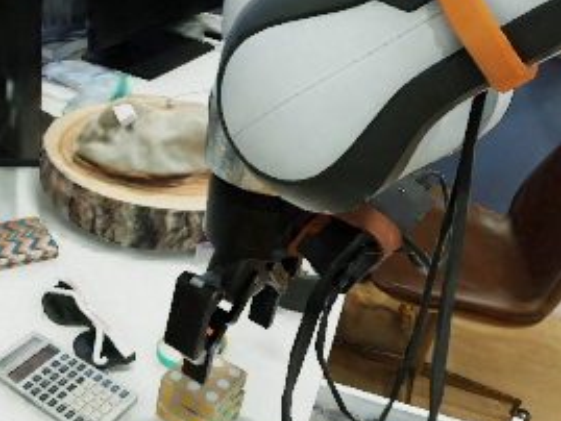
Need to know the nearer one: the grey calculator at [86, 390] or the brown chair at [555, 226].
=> The grey calculator
Estimate the distance between the camera and the spot at pixel [378, 280].
=> Approximately 4.4 feet
I'm trying to tell which is farther from the camera, the spot at pixel [501, 234] or the spot at pixel [230, 280].
=> The spot at pixel [501, 234]
Okay, the spot at pixel [236, 34] versus the spot at pixel [539, 176]: which one's closer to the camera?
=> The spot at pixel [236, 34]
Between the grey calculator at [86, 390] and the spot at pixel [532, 146], how far is it?
=> Approximately 5.6 feet
What is the depth value of the spot at pixel [205, 357]?
=> Approximately 1.6 feet
Depth estimate for the spot at pixel [532, 146], please.
=> Approximately 6.4 feet
